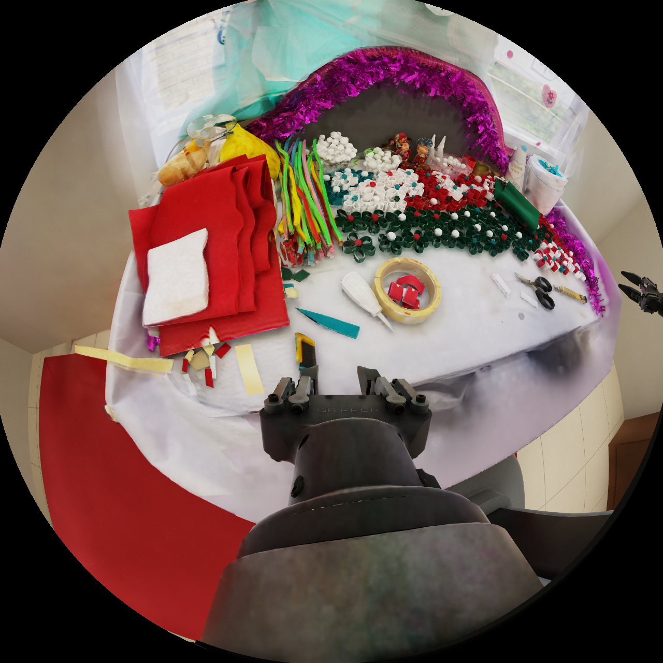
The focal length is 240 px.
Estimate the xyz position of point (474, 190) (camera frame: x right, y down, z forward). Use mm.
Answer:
(308, -304, 377)

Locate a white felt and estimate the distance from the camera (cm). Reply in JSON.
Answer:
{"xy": [167, 288], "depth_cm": 25.0}

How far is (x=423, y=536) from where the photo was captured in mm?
24

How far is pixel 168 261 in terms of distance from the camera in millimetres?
259

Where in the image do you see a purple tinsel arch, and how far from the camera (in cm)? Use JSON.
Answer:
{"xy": [276, 129], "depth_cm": 31.9}

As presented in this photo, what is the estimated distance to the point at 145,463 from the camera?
2.184ft

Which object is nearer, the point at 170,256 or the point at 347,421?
the point at 347,421

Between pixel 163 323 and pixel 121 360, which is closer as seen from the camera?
pixel 121 360

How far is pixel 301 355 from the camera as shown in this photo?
0.868 feet

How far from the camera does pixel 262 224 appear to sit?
299mm

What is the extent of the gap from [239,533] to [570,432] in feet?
5.531

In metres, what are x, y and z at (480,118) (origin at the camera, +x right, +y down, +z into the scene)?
(0.321, -0.459, 0.284)

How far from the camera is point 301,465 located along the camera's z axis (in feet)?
0.236

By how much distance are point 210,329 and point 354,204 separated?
28.8 centimetres

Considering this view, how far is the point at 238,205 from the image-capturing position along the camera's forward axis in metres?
0.272

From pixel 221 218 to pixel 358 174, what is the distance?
0.285 m

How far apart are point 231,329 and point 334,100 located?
43.6cm

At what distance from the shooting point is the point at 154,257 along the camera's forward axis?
0.837 ft

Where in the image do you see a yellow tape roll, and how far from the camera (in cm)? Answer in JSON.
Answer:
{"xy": [431, 282], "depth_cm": 29.6}

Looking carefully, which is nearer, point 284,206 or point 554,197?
point 284,206
